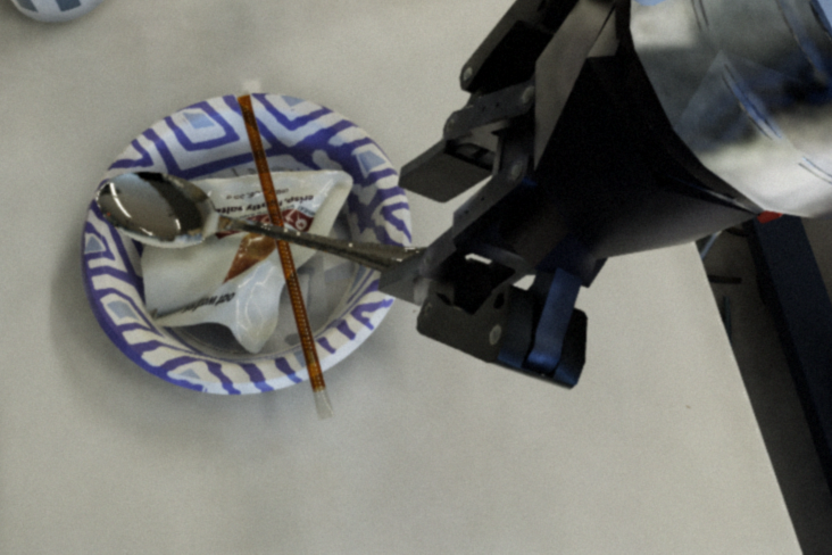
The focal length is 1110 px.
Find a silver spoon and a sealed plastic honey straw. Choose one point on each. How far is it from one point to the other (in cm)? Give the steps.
Silver spoon: at (152, 197), depth ≈ 52.3 cm
Sealed plastic honey straw: at (297, 301), depth ≈ 48.4 cm
Gap in the image plane ≈ 8.3 cm
Depth gap = 52.3 - 48.4 = 3.9 cm
Distance = sqrt(gap in the image plane^2 + depth gap^2) = sqrt(8.3^2 + 3.9^2) = 9.2 cm
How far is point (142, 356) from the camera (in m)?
0.48
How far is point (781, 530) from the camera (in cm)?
47.1
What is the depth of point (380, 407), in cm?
50.1
